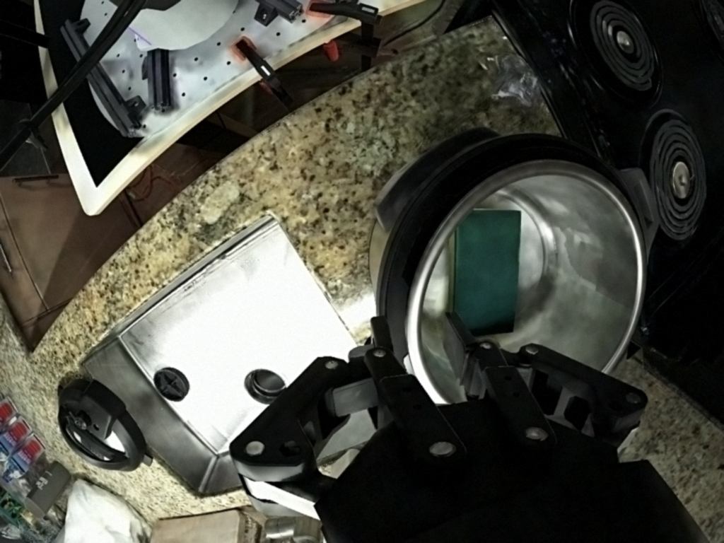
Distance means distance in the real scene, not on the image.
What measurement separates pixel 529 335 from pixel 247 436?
315mm

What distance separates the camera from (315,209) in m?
0.374

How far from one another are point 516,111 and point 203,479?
92.2cm

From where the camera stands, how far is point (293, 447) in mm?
75

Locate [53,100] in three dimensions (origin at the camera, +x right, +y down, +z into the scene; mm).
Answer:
(-125, -69, 73)

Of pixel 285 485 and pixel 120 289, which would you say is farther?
pixel 120 289

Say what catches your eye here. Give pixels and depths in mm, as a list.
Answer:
- crumpled wrapper (520, 85): 322 mm
- pressure cooker lid (88, 421): 386 mm
- black sink stopper (166, 380): 585 mm

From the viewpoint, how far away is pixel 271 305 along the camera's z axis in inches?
22.32

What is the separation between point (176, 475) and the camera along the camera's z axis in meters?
0.513

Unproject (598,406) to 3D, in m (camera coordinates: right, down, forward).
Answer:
(0.078, 0.044, 0.079)

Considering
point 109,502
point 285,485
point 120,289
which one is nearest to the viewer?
point 285,485

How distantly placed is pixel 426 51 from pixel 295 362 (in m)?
0.566

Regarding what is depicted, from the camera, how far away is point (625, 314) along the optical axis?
0.656 feet

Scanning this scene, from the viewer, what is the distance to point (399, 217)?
0.199 meters

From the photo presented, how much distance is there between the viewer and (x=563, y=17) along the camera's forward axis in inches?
10.23

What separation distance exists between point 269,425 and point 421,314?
122 mm

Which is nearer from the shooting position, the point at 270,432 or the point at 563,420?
the point at 270,432

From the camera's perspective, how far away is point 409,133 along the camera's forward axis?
1.160 ft
